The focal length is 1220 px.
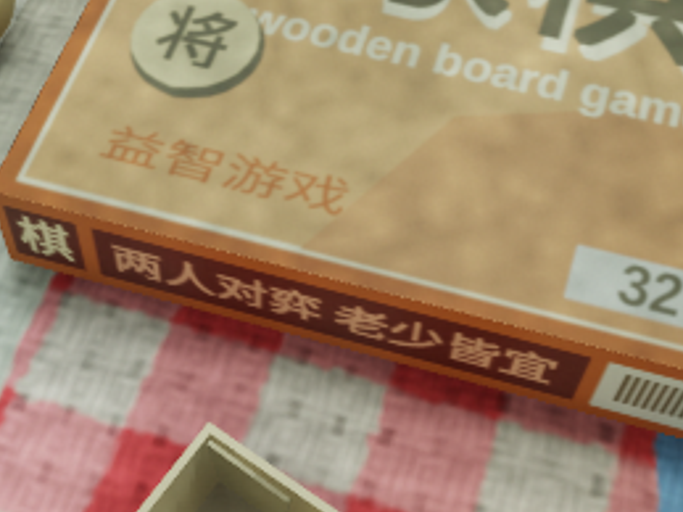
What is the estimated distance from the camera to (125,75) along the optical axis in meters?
0.201

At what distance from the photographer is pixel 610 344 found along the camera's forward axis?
0.176m

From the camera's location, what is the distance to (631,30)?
0.204 m

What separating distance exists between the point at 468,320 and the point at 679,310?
0.101 ft

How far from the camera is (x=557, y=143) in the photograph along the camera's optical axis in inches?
7.61

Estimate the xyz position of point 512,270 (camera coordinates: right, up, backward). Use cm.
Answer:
(2.6, -0.2, -18.3)

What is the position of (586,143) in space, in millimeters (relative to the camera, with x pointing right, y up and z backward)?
(39, 18, -193)

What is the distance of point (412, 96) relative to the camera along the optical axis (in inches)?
7.80

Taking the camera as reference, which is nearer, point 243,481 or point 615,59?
point 243,481

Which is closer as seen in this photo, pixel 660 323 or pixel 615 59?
pixel 660 323

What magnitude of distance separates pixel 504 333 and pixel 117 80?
7.6cm

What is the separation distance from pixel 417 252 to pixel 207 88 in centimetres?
4.6

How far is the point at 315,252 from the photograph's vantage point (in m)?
0.185

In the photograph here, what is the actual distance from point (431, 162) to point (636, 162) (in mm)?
32

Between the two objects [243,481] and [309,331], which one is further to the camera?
[309,331]

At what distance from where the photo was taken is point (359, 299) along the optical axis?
7.27 inches

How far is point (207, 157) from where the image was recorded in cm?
19.3
